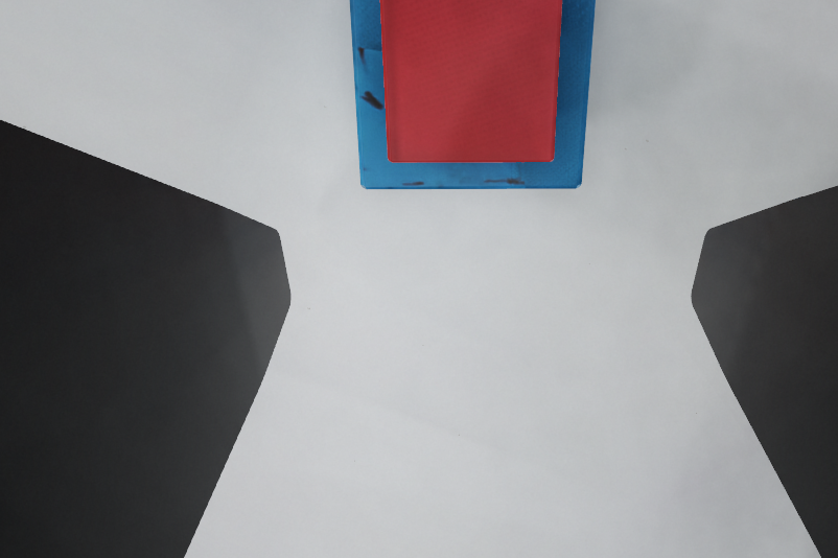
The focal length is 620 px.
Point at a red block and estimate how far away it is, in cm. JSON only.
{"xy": [473, 85], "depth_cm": 10.1}
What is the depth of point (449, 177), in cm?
13.7
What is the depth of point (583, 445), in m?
0.228
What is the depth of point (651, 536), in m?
0.245
